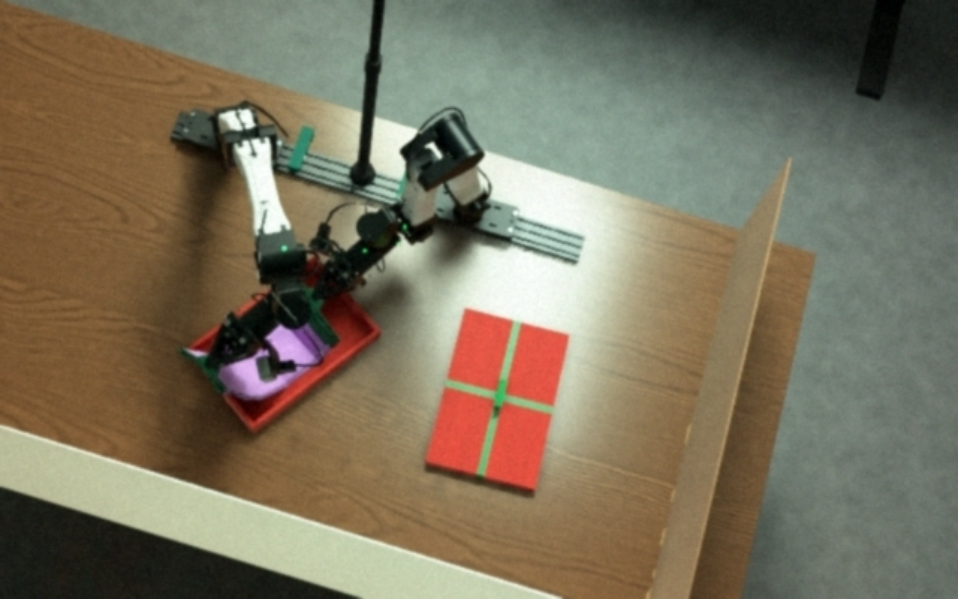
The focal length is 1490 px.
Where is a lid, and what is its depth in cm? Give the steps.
Location: (482, 415)
Opposite edges: (479, 477), (519, 322)
Apparent span = sqrt((519 - 479)**2 + (477 - 322)**2) = 160 px
Actual span ~ 32.6 cm
Depth = focal length * actual span / apparent span = 1490 * 32.6 / 160 = 303.6 cm
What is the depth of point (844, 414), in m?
3.797
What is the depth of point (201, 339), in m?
2.871
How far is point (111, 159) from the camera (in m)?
3.026
